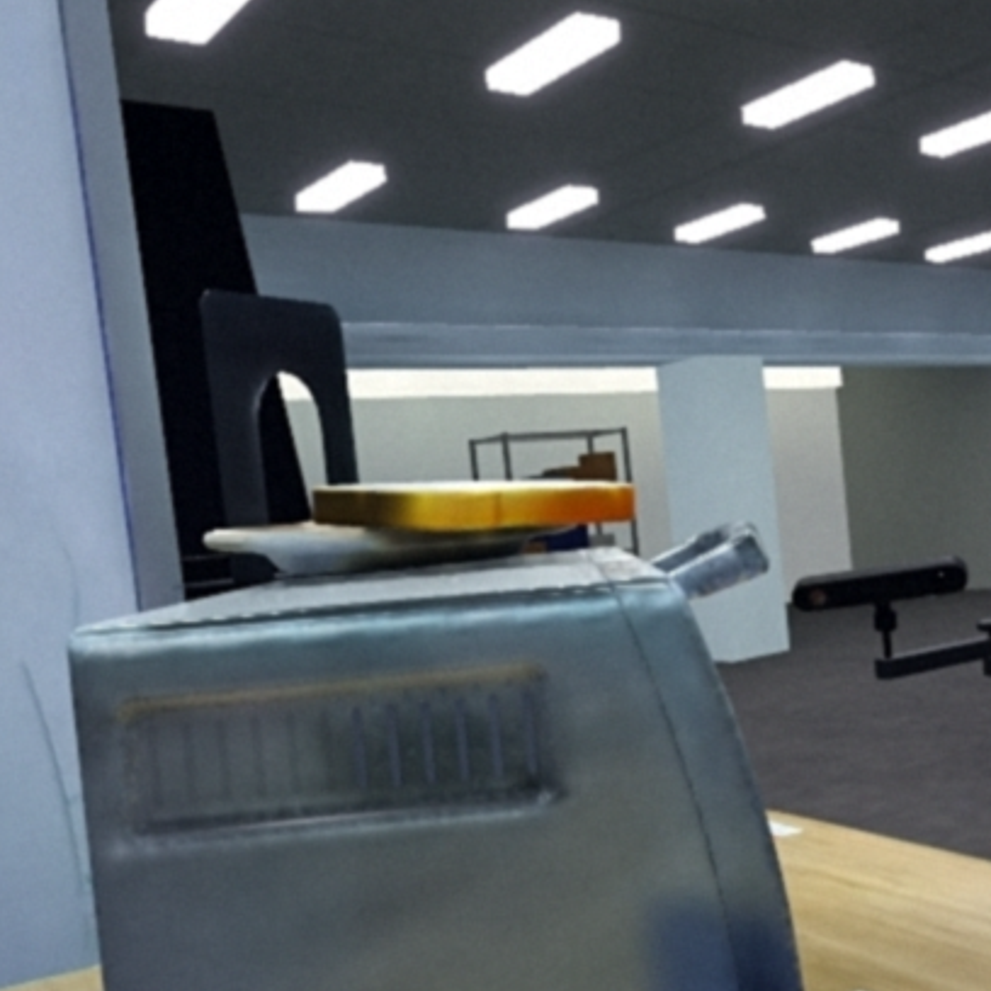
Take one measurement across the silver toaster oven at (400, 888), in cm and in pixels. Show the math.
True size ≈ 22.2 cm
Edge pixels: (97, 927), (774, 842)
Size in the image = √((774 - 97)² + (927 - 842)²) = 682 px
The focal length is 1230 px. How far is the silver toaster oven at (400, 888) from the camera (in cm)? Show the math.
Depth = focal length · true size / size in the image = 1230 · 22.2 / 682 = 40.0 cm
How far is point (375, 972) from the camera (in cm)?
40.4
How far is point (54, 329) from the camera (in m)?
1.28
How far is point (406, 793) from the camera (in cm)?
40.5
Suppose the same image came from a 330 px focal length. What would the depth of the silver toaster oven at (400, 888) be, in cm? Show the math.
Depth = focal length · true size / size in the image = 330 · 22.2 / 682 = 10.7 cm
